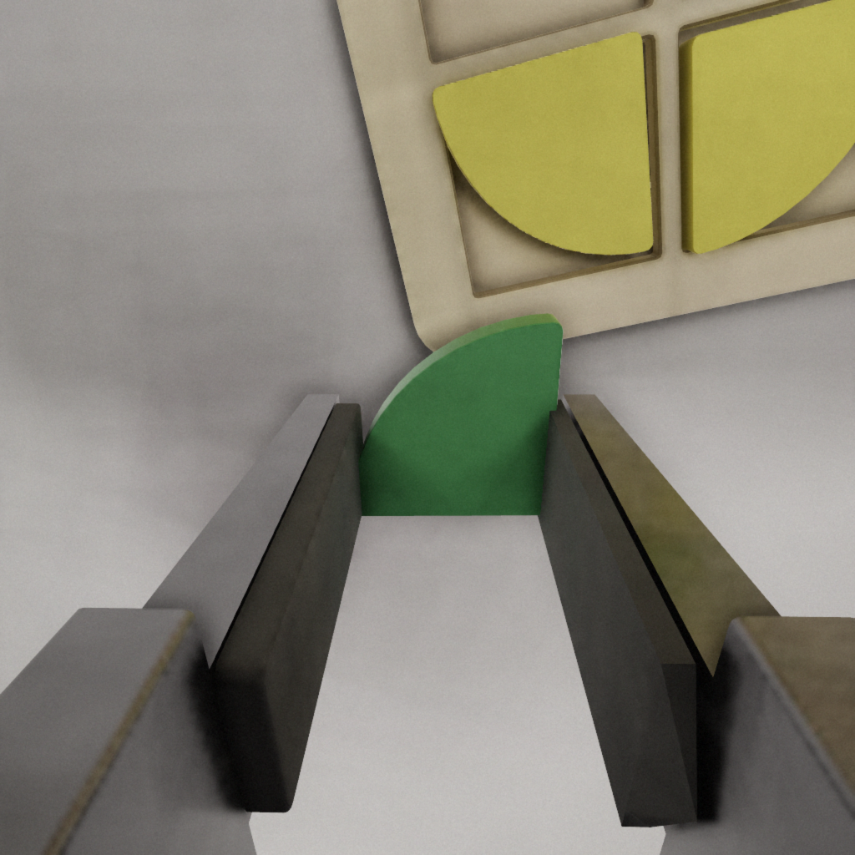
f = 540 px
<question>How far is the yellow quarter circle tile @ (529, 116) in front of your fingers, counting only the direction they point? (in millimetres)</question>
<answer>14 millimetres</answer>
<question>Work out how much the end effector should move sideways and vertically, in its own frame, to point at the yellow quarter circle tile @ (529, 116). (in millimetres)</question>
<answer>9 millimetres to the right, 40 millimetres up</answer>
